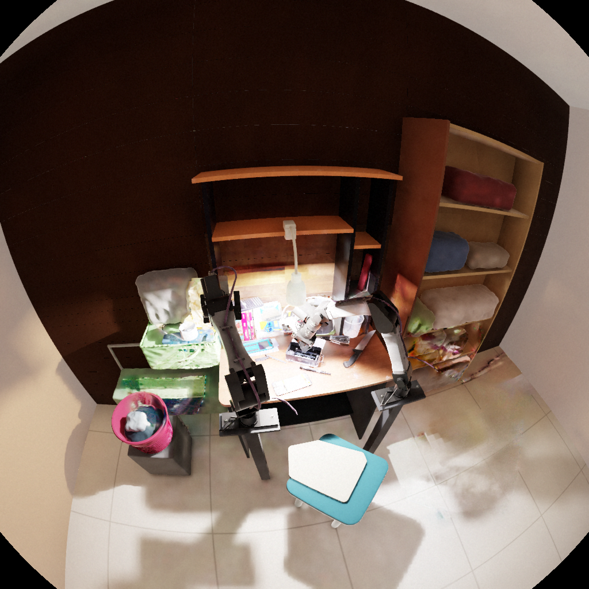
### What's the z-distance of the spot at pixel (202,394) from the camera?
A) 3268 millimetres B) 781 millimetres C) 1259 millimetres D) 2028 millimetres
C)

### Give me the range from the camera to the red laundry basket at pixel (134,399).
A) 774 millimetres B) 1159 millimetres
B)

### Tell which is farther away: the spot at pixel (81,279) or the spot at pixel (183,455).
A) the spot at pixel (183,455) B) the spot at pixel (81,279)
A)

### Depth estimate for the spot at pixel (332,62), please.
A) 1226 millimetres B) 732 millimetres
B)

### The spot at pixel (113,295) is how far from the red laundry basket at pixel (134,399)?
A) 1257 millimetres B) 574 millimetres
B)

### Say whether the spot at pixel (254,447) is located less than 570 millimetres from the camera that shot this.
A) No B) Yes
A)

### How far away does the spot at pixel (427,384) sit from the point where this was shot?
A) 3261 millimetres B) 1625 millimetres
B)

